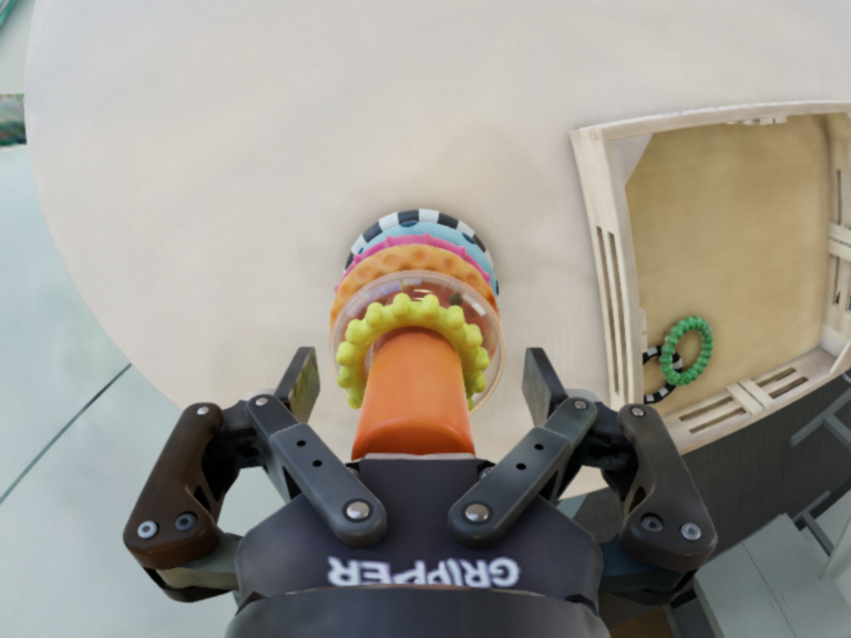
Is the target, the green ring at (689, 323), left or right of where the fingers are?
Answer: right
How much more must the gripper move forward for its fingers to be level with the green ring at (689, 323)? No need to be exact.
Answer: about 4 inches
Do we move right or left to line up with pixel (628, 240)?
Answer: right
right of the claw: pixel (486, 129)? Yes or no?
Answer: yes
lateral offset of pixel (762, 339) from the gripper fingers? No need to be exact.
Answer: 13 inches to the right
